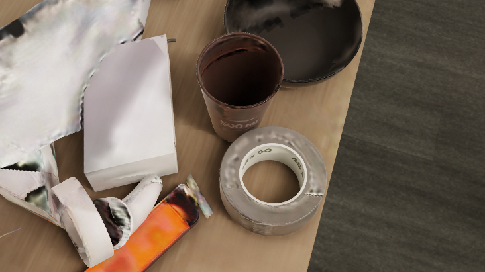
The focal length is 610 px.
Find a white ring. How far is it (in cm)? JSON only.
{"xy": [81, 214], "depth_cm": 60.5}
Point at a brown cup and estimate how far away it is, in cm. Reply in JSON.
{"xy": [231, 63], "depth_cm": 69.6}
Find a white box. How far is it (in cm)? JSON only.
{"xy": [113, 116], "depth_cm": 68.9}
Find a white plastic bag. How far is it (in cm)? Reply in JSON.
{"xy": [46, 64], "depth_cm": 69.0}
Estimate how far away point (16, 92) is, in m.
0.677
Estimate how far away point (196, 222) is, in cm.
69.0
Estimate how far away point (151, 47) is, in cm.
72.8
